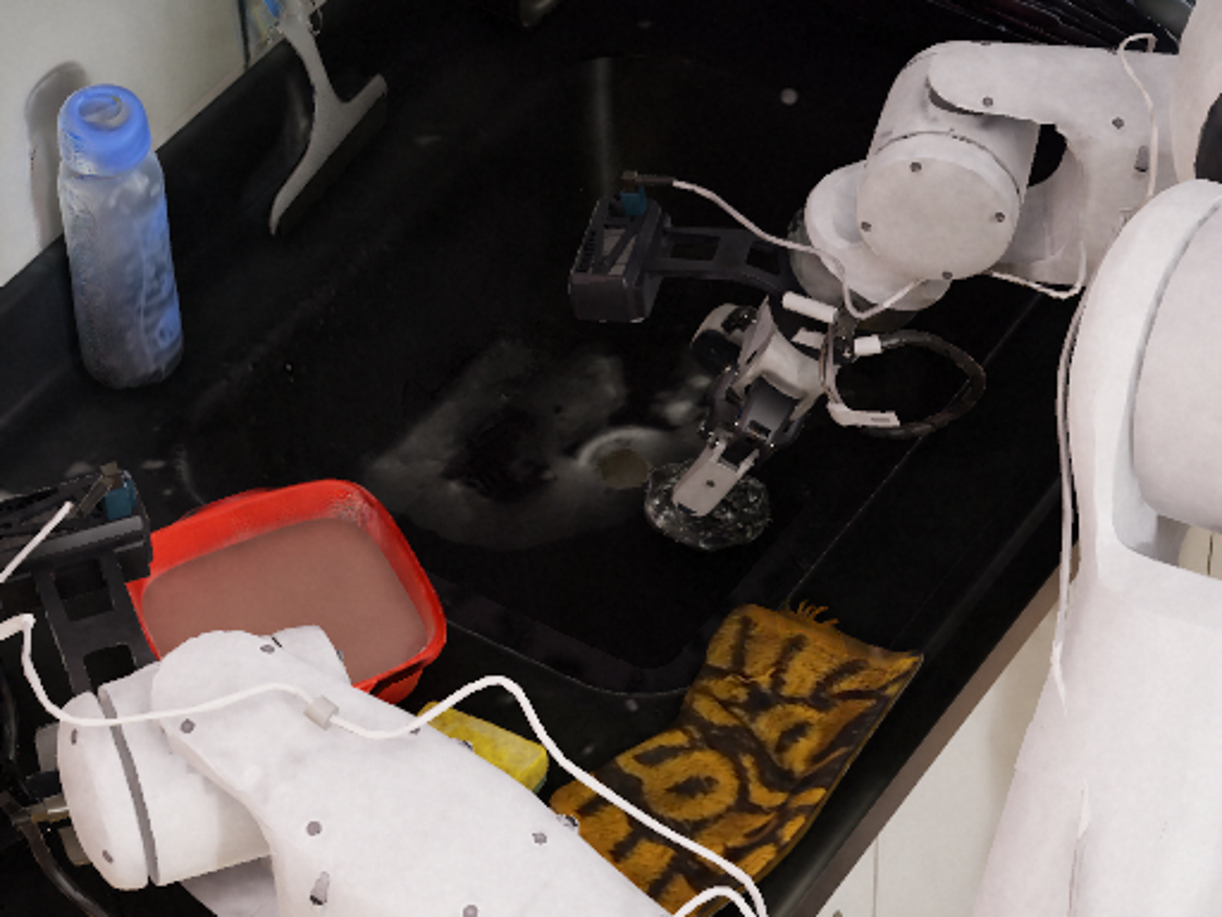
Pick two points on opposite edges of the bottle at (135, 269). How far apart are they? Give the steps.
Actual size: about 5.2 cm
Endpoints: (71, 278), (172, 265)
Size in pixels = sqrt((172 - 71)^2 + (278 - 265)^2) = 102 px
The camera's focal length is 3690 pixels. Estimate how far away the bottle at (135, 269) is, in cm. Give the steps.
Depth = focal length * actual size / size in pixels = 3690 * 5.2 / 102 = 188.1 cm
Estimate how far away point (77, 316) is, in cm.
190.6
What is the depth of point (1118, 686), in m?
1.18
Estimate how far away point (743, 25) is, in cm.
213.7
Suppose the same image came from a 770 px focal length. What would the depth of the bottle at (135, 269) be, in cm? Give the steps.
Depth = focal length * actual size / size in pixels = 770 * 5.2 / 102 = 39.3 cm
